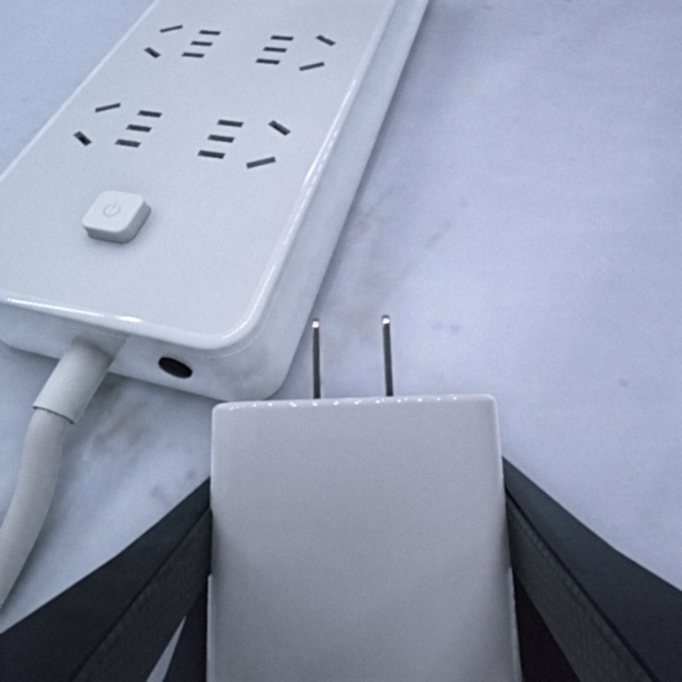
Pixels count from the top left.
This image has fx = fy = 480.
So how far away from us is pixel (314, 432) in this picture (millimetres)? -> 73
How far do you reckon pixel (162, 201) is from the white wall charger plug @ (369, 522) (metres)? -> 0.091
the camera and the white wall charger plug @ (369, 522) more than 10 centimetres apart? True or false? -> false
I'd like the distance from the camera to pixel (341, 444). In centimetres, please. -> 7.3
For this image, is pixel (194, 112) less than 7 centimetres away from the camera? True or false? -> false
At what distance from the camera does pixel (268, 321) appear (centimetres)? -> 10.4
